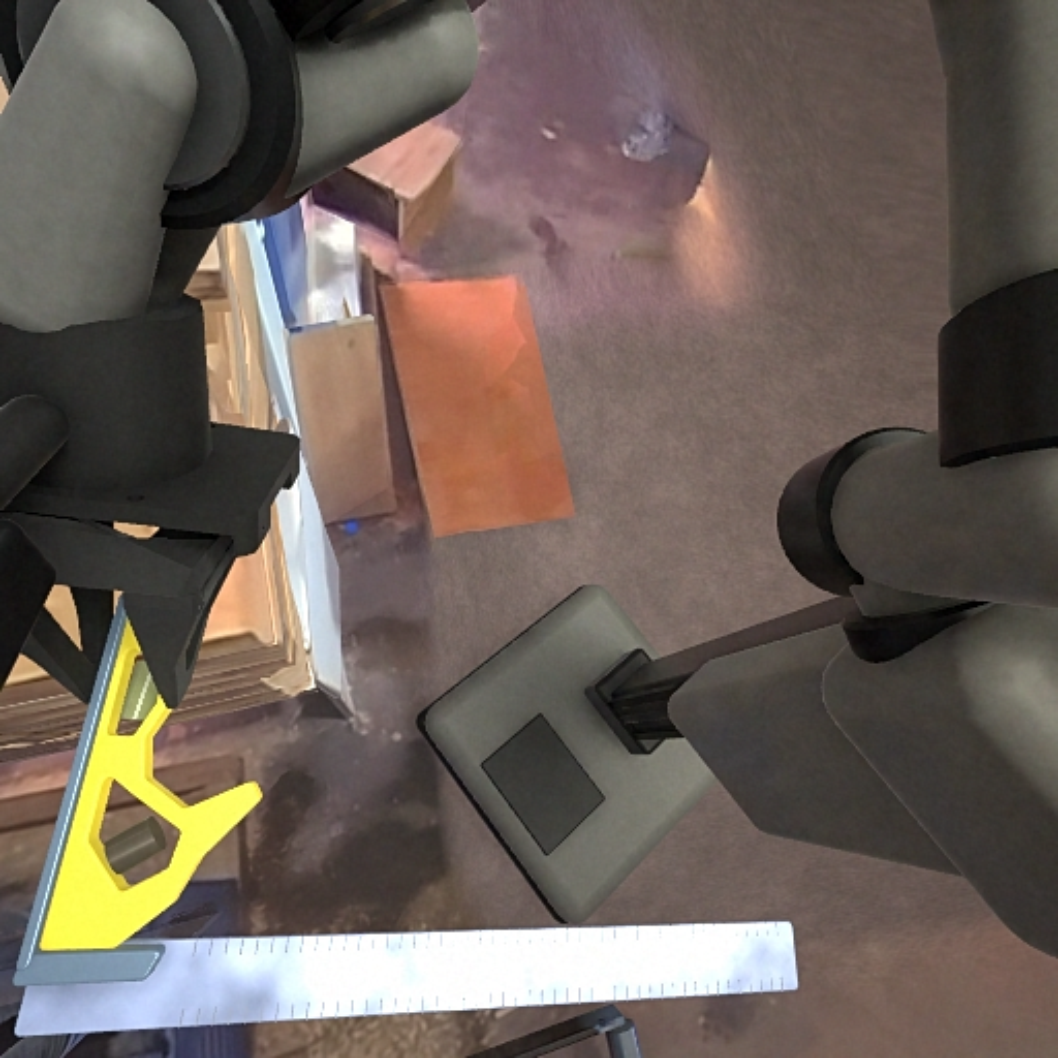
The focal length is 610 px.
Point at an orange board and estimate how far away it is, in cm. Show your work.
Pixel: (505, 443)
Edge pixels: (407, 415), (547, 385)
Size in the image = sqrt((547 - 407)**2 + (415 - 385)**2) = 143 px
Physical size ~ 38.9 cm
Distance = focal length * physical size / size in the image = 610 * 38.9 / 143 = 165.9 cm
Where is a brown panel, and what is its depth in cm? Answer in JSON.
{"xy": [348, 459], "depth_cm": 129.3}
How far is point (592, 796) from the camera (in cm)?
113.7
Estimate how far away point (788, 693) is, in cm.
44.2
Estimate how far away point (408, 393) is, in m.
1.555
